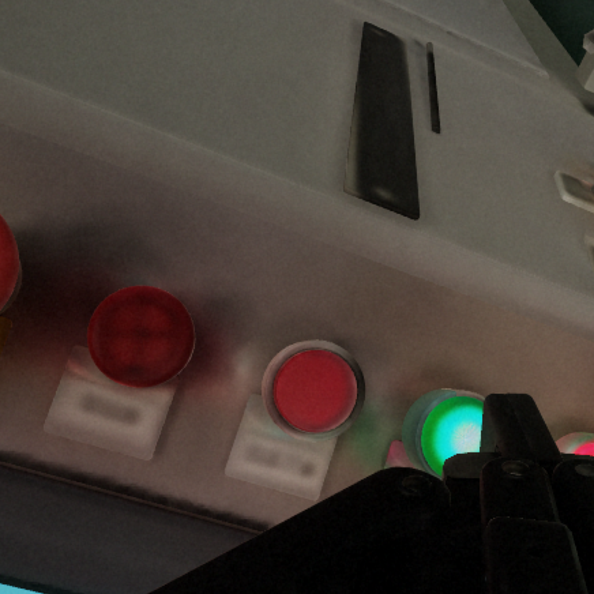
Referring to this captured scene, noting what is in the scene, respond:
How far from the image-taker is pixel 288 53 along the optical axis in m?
0.33

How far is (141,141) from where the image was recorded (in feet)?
0.73

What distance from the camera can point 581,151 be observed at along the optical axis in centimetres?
38.3

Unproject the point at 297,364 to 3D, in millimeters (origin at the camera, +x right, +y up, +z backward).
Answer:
(1, -20, -205)

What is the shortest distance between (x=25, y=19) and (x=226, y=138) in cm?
8.2

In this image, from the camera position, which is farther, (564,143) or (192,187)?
(564,143)

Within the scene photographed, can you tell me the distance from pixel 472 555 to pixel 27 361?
0.481 ft

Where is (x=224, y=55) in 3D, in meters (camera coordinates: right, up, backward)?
(-0.029, 0.099, -0.297)

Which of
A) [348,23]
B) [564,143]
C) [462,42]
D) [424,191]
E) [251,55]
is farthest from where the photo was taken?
[462,42]

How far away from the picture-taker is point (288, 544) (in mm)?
98

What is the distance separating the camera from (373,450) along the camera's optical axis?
0.22 m

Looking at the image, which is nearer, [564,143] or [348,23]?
[564,143]

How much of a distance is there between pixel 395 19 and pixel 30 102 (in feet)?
1.03

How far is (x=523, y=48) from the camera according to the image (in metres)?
0.55

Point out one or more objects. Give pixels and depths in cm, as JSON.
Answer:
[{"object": "dark narrow strip", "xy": [383, 115], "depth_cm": 29.9}, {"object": "plain red button", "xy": [312, 383], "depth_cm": 20.6}]

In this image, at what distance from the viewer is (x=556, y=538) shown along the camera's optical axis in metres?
0.09

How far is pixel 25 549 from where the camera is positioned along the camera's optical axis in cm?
20.0

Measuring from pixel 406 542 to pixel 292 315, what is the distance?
11.9cm
